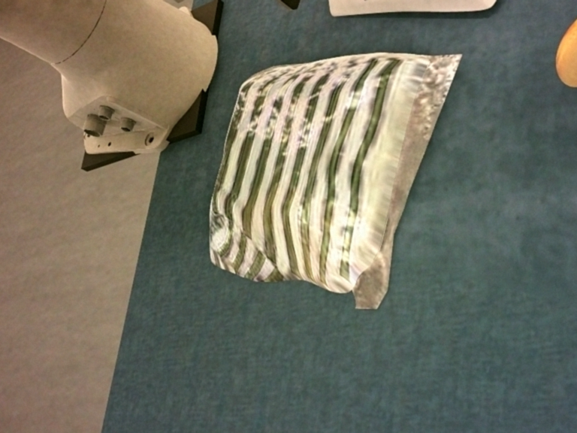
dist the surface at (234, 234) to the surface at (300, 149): 104 mm
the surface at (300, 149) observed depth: 820 mm
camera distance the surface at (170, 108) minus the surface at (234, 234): 132 mm
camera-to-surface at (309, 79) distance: 847 mm
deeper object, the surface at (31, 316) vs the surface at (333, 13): The surface at (31, 316)
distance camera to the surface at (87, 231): 2472 mm
